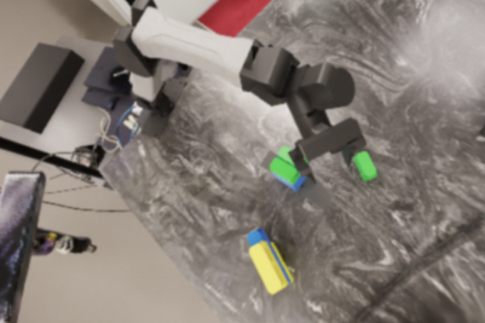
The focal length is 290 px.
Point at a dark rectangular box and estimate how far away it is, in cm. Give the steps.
Location: (46, 76)
Edges: (15, 125), (62, 47)
Span in pixels = √((62 − 15)² + (125 − 47)²) = 91 px
Physical span ≈ 37.9 cm
Depth = focal length × physical span / span in pixels = 290 × 37.9 / 91 = 120.8 cm
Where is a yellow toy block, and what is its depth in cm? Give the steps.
Location: (261, 253)
Edges: (256, 243), (279, 290)
Span in pixels = √((279 − 256)² + (290 − 243)²) = 52 px
Physical span ≈ 9.4 cm
Depth = focal length × physical span / span in pixels = 290 × 9.4 / 52 = 52.4 cm
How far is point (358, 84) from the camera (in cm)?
79.1
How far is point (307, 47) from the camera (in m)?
0.861
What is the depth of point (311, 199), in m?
0.709
